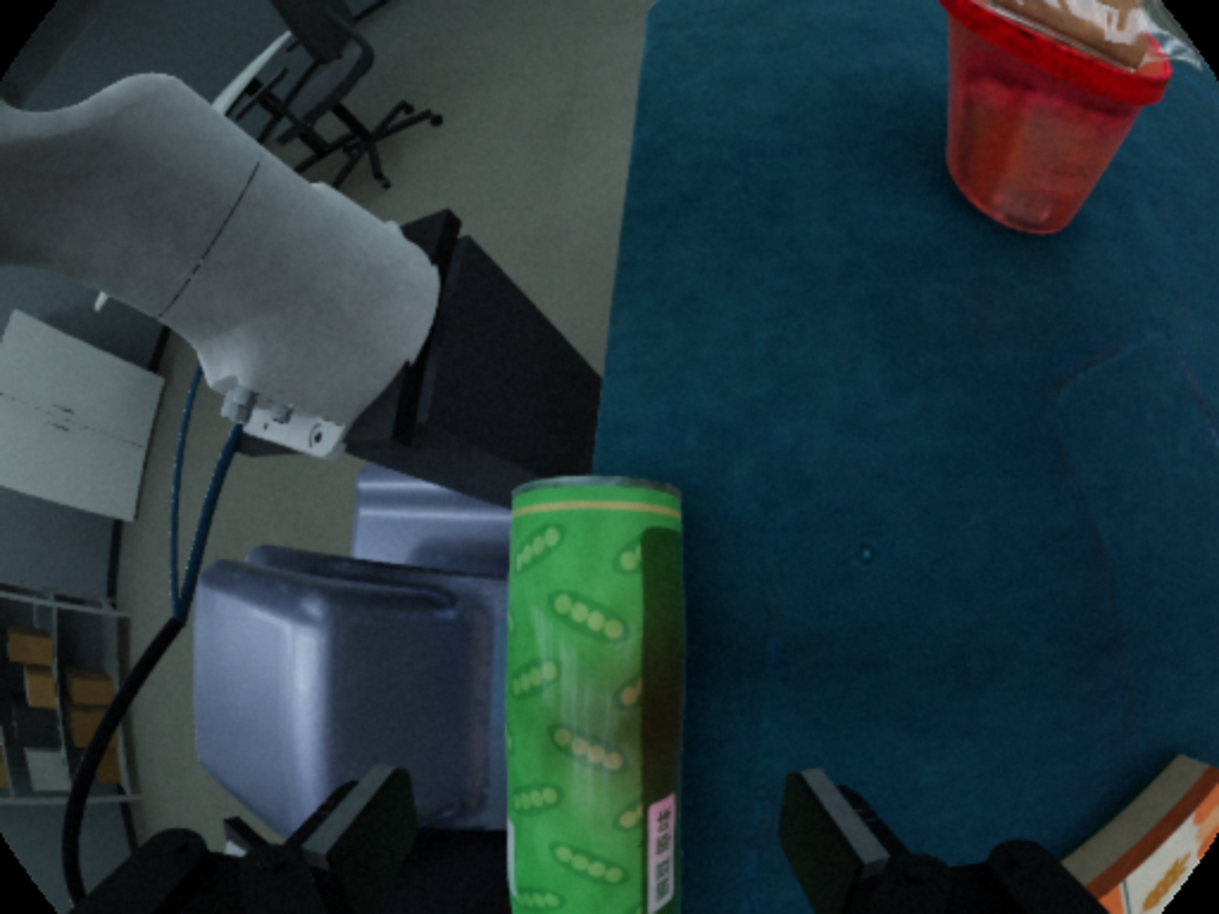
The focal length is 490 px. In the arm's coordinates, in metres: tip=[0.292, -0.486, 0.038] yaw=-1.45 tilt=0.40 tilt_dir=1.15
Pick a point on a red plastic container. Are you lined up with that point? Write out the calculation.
Red plastic container: at (1022, 167)
Spot straight below the gripper: (651, 747)
Offset right in the picture ≈ 0.183 m
Offset up in the picture ≈ 0.214 m
Picture right, in the arm's axes = (cos(yaw), sin(yaw)) = (cos(-1.45), sin(-1.45)) = (0.121, -0.993)
Picture up, in the arm's axes = (-sin(yaw), cos(yaw)) = (0.993, 0.121)
Move = offset right × picture right + offset up × picture up = 0.183 × (0.121, -0.993) + 0.214 × (0.993, 0.121) = (0.235, -0.156) m
Goal = tip + move = (0.292, -0.486) + (0.235, -0.156) = (0.527, -0.642) m
Length of the move = √(0.235² + (-0.156)²) = 0.282 m
Lined up (within 0.02 m)? 0.282 ≥ 0.02, so no
